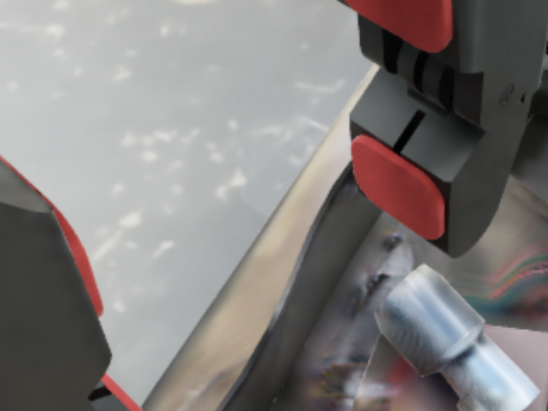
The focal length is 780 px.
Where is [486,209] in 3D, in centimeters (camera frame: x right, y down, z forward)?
(6.5, 0.1, 23.5)

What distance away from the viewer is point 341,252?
0.375m

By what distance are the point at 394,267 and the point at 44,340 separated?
285mm

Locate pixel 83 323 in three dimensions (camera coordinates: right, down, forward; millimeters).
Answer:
(-30, 19, 128)

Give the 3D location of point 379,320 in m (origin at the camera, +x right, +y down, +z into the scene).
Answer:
(0.042, 0.046, 0.307)

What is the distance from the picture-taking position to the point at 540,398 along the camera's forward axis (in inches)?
12.05

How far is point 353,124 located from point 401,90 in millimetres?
17

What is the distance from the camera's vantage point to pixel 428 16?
0.165 metres

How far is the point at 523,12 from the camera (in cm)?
17.7

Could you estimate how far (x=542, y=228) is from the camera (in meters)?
0.399

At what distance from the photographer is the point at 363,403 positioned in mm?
307

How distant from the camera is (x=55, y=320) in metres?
0.122

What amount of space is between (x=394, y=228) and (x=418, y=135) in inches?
7.62

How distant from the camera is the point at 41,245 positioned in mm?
112

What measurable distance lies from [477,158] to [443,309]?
0.091 meters

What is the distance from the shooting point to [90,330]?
130 mm
